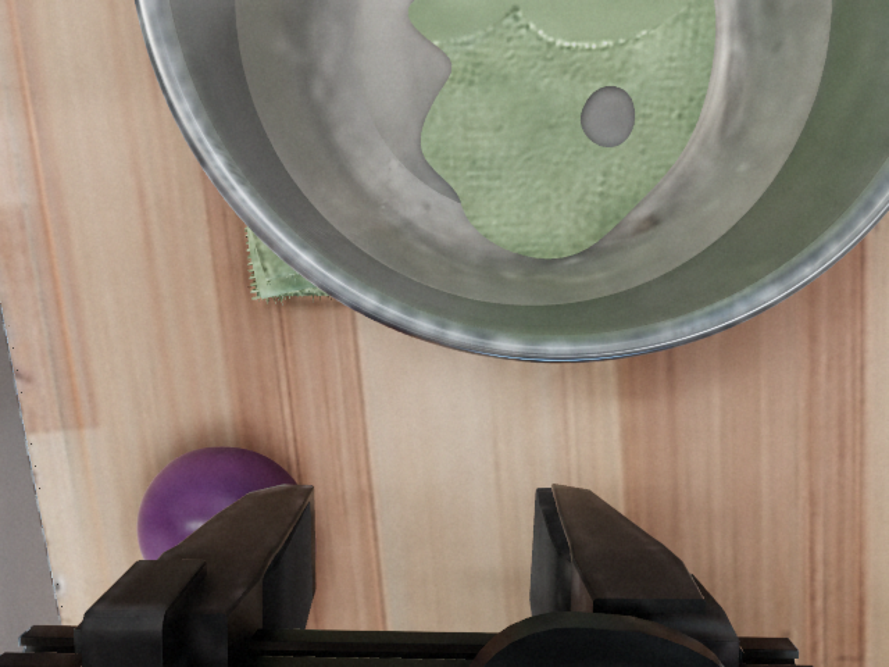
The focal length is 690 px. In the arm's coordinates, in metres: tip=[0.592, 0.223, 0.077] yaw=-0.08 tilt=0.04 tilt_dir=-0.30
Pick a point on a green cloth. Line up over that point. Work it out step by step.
Green cloth: at (510, 185)
Where the gripper would land: (421, 473)
Gap right in the picture ≈ 0.020 m
Gap up in the picture ≈ 0.067 m
Picture right, in the arm's axes = (cos(yaw), sin(yaw)) = (cos(-0.08), sin(-0.08)) = (0.997, -0.080)
Picture up, in the arm's axes = (-sin(yaw), cos(yaw)) = (0.080, 0.997)
Move = gap right × picture right + gap up × picture up = 0.020 × (0.997, -0.080) + 0.067 × (0.080, 0.997) = (0.025, 0.065) m
Goal = tip + move = (0.592, 0.223) + (0.025, 0.065) = (0.617, 0.288) m
Distance to move = √(0.025² + 0.065²) = 0.070 m
Lined up before moving (within 0.02 m)? 0.070 ≥ 0.02, so no
